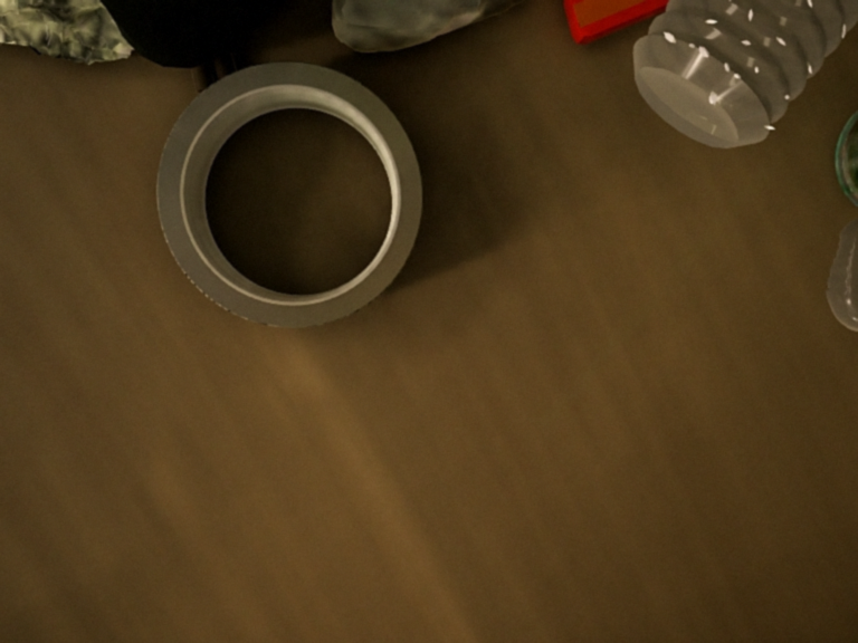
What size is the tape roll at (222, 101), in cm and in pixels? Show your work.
Physical size ≈ 9.5 cm
Edge pixels: (156, 194), (423, 194)
Apparent size = 423 − 156 = 267 px
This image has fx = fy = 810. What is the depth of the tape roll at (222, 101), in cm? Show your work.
Depth = focal length × physical size ÷ apparent size = 810 × 9.5 ÷ 267 = 28.8 cm
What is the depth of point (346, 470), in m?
0.340
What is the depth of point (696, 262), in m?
0.345
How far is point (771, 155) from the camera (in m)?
0.344
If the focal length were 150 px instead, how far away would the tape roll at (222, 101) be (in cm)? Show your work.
Depth = focal length × physical size ÷ apparent size = 150 × 9.5 ÷ 267 = 5.3 cm
